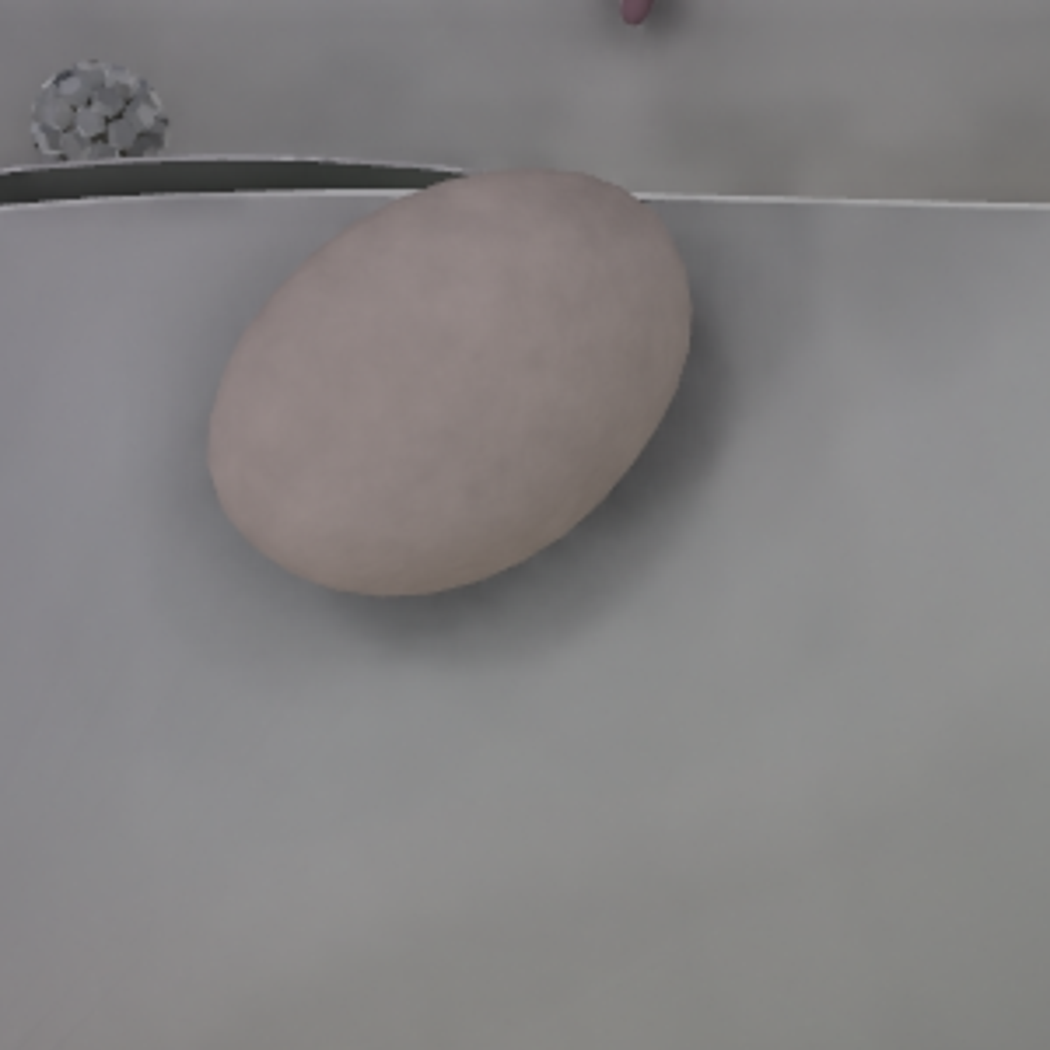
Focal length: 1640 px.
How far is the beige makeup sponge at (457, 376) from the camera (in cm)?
18.9
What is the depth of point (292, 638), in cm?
21.4
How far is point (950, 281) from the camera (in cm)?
22.2
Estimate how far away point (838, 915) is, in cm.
21.7
